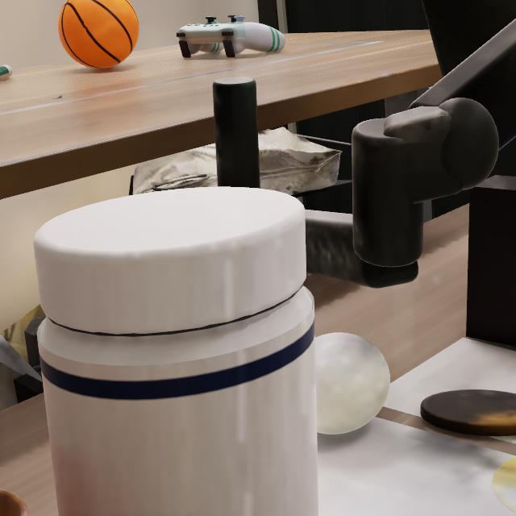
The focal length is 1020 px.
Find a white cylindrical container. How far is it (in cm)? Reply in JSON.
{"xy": [225, 427], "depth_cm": 35.4}
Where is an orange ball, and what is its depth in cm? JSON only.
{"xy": [99, 27], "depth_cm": 142.1}
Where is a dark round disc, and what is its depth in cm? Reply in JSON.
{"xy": [467, 408], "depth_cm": 66.1}
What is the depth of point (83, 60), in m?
1.458
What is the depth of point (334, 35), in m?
1.784
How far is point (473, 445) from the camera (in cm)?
63.0
